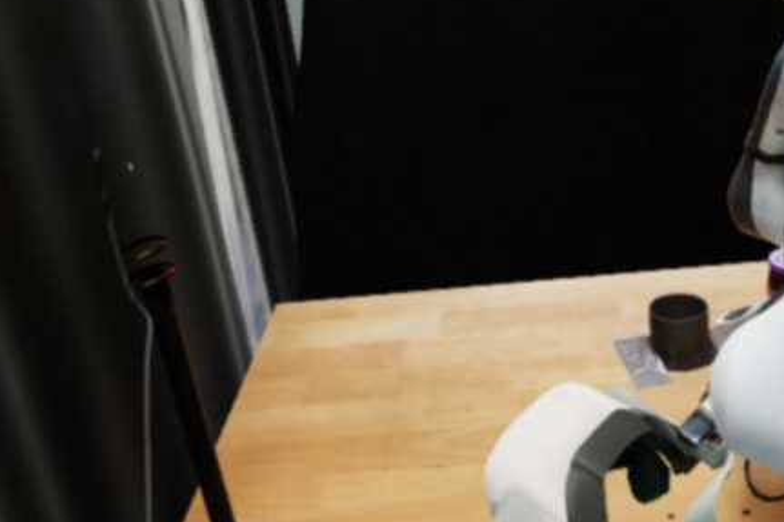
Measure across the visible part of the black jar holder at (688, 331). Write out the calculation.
Actual span ~ 13.1 cm
Opposite edges: (622, 361), (709, 318)
Span in pixels = sqrt((709 - 622)**2 + (361 - 318)**2) = 97 px
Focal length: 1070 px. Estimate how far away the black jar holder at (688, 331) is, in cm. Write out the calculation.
Depth = focal length * actual span / span in pixels = 1070 * 13.1 / 97 = 144.5 cm
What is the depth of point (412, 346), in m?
1.549
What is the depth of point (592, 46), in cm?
175.5
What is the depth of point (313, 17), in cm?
169.5
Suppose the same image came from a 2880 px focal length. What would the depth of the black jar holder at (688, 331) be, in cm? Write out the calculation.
Depth = focal length * actual span / span in pixels = 2880 * 13.1 / 97 = 388.9 cm
